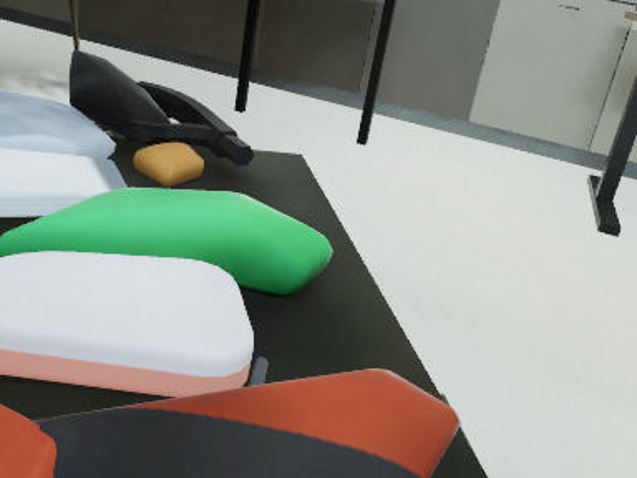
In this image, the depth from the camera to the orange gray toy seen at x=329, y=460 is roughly 11.0 centimetres.
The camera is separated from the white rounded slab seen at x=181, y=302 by 14.2 centimetres.
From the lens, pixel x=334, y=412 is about 11.9 centimetres away.
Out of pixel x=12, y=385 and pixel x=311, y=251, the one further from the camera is pixel x=311, y=251.
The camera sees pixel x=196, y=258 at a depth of 17.2 centimetres.
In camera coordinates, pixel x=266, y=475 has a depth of 10.4 centimetres.
